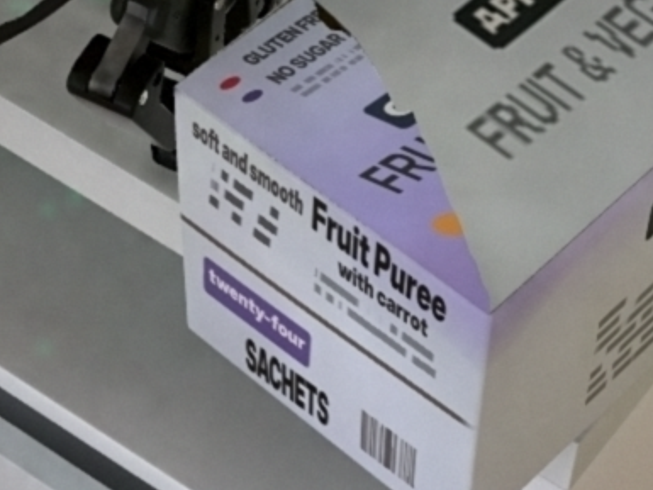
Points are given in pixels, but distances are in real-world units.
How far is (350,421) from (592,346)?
90 mm

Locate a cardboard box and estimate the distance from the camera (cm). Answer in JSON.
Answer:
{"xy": [385, 161], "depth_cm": 81.0}

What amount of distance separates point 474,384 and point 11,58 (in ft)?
0.985

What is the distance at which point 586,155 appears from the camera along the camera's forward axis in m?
0.814

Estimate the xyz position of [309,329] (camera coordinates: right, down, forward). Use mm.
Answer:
(-6, 29, 862)

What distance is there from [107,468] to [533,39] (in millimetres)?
687

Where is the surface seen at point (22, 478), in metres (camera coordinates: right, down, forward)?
(-0.142, 0.110, 1.178)

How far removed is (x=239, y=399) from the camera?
117.2 cm

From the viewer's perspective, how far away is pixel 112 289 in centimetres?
120.9

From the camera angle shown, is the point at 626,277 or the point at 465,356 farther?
the point at 626,277

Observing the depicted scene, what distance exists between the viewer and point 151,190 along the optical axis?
3.210 feet

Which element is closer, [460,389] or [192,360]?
[460,389]

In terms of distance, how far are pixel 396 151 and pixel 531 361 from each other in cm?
8.3

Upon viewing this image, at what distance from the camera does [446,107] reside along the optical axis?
82.5 cm

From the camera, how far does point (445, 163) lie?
2.658ft

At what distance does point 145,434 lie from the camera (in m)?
1.158

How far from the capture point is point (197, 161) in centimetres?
84.5

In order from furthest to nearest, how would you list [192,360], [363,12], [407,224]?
[192,360] → [363,12] → [407,224]
